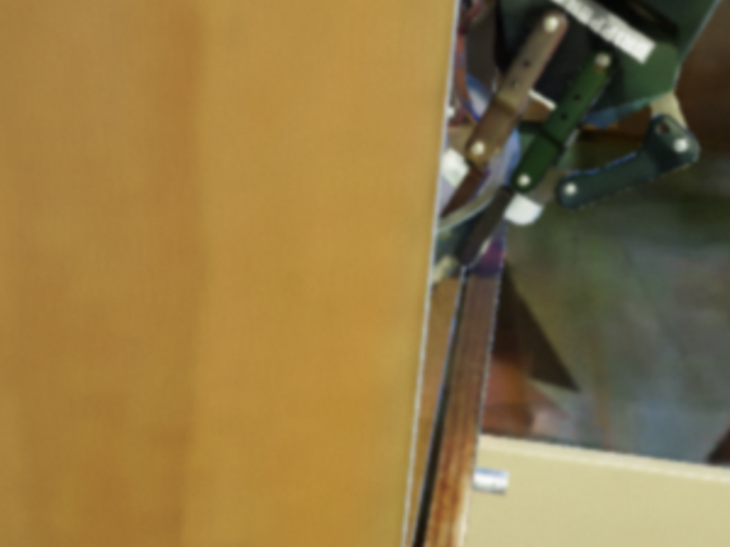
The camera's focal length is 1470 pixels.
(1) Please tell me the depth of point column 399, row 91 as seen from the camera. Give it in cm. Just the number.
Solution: 39.2
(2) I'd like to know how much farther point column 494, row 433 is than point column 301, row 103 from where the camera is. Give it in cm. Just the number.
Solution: 195.1
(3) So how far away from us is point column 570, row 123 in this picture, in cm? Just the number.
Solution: 57.9
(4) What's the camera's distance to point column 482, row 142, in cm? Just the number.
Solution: 59.2
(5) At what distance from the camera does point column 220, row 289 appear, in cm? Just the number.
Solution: 43.6
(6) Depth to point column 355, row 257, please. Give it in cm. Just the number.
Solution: 42.2
